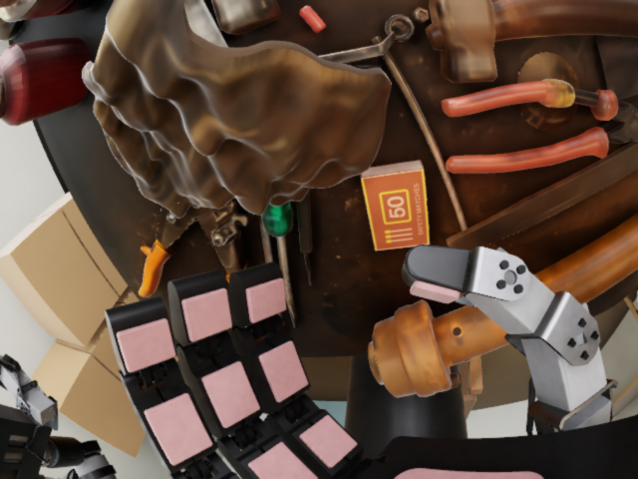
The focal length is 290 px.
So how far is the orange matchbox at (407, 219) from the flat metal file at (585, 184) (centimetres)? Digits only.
14.7

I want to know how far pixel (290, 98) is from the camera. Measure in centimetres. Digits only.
11.0

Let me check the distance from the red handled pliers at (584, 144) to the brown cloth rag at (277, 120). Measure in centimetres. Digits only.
19.5

